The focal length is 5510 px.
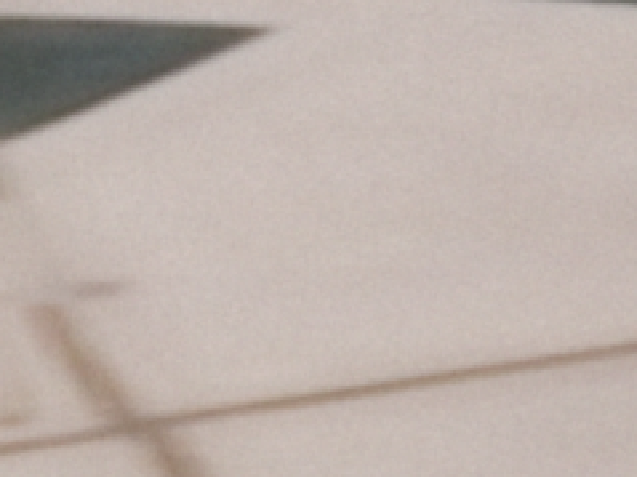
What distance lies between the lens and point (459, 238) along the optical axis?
616mm

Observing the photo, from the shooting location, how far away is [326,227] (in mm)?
626

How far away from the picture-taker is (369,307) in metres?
0.595

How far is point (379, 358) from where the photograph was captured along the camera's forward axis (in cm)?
57.8

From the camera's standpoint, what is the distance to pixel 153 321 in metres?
0.599

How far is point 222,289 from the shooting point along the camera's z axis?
607 millimetres

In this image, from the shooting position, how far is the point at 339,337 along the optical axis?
586 millimetres

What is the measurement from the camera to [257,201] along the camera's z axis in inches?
25.17
